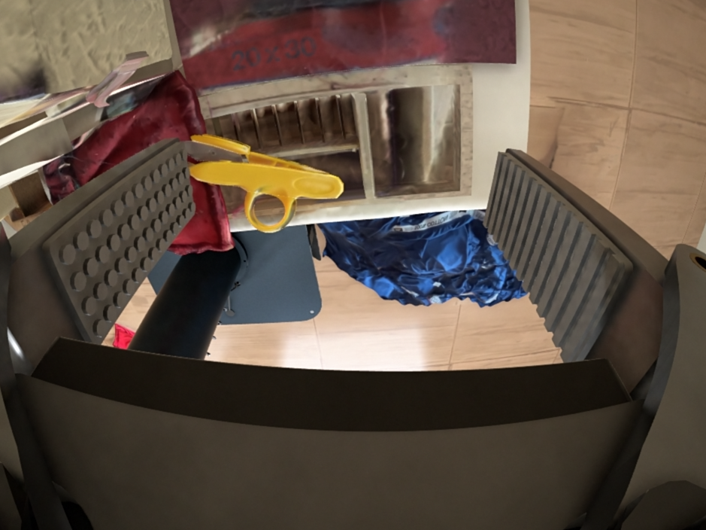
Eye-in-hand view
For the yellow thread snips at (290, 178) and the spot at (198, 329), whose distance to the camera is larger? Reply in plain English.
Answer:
The spot at (198, 329), by depth.
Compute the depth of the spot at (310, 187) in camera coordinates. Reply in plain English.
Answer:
Close to 228 millimetres.
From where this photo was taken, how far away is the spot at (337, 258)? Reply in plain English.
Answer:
1199 millimetres.
